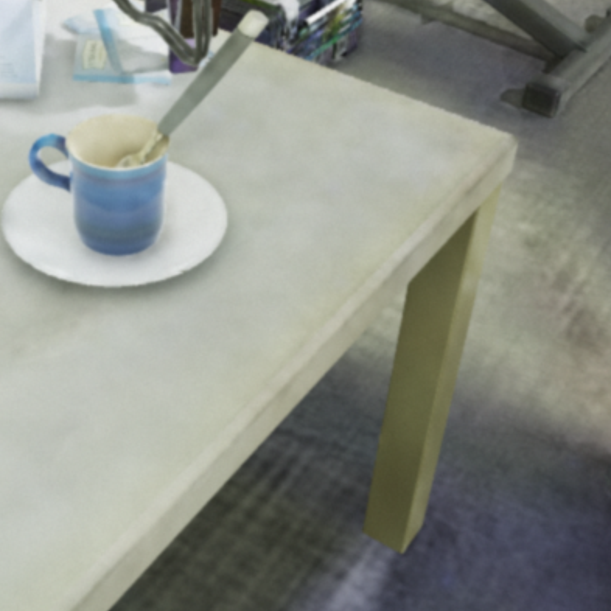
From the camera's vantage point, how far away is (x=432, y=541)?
1.138 meters

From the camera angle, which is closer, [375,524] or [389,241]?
[389,241]

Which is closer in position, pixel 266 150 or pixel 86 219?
pixel 86 219

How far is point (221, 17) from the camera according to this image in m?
1.643

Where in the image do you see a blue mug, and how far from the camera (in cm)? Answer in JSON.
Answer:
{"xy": [98, 143], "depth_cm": 70.7}

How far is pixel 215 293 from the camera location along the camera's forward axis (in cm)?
70.0

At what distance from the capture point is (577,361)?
1.357m

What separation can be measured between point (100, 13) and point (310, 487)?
0.535m

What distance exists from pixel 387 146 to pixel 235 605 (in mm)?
457

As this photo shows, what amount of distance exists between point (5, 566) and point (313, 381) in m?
0.219

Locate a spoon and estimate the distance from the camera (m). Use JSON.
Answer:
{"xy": [249, 34], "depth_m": 0.657}

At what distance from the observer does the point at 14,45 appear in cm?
82.1

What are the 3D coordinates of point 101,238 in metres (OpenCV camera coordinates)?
(-0.122, -0.040, 0.693)

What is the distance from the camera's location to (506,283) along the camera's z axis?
1.455 m

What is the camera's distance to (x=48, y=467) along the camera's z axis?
1.916ft

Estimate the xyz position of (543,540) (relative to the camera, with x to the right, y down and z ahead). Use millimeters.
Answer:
(227, 224, 1154)

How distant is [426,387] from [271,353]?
349 millimetres

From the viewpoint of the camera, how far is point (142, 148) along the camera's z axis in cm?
71.1

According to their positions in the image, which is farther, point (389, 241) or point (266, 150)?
point (266, 150)
